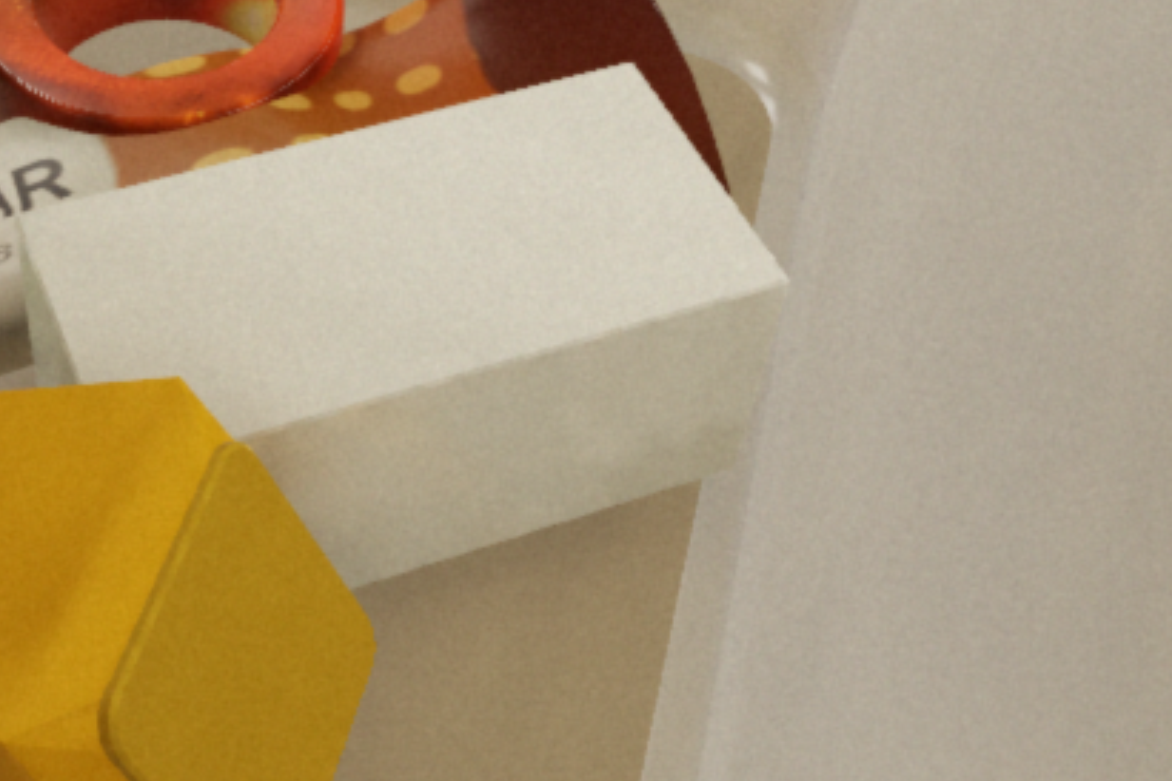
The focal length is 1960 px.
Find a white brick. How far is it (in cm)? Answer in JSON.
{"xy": [332, 334], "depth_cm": 17.2}
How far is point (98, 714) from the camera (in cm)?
12.9
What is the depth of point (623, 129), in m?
0.19
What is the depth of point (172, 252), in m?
0.18
